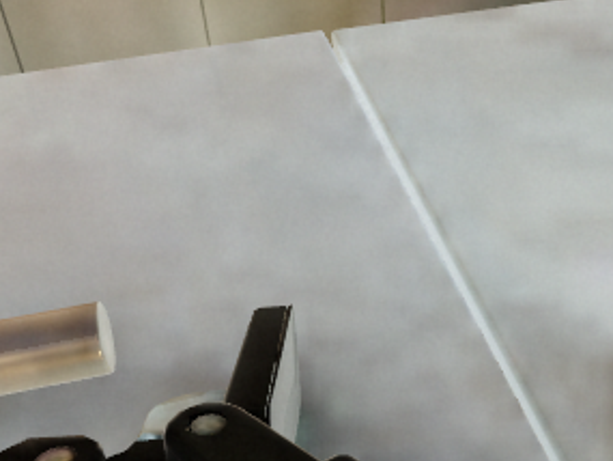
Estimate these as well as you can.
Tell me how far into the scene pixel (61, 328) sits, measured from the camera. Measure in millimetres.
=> About 132 mm
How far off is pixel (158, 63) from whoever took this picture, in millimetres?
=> About 303 mm
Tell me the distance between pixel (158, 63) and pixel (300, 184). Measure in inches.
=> About 4.2 in
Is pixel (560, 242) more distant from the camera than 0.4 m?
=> No
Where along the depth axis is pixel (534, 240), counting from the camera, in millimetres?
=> About 195 mm
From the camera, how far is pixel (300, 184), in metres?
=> About 0.223 m
